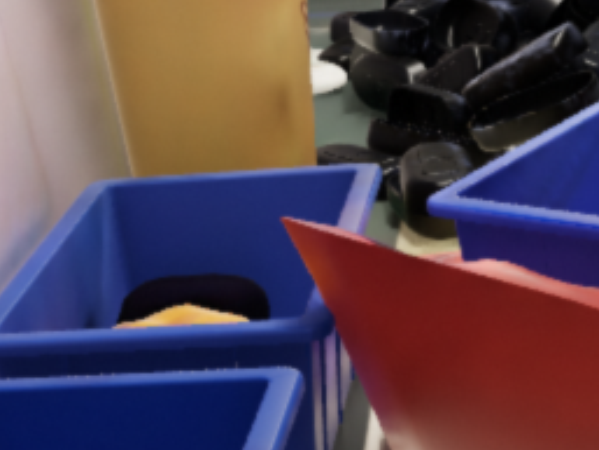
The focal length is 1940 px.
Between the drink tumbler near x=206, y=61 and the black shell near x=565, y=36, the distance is 18 cm.
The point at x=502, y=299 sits 45 cm from the camera.
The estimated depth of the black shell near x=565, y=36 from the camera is 78 cm.
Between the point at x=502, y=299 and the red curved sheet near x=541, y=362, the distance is 2 cm.
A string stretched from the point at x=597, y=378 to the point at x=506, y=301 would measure 3 cm.
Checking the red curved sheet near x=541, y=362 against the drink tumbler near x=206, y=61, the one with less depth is the red curved sheet.
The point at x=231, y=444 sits 47 cm from the camera.
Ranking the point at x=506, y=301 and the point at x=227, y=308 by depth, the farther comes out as the point at x=227, y=308.
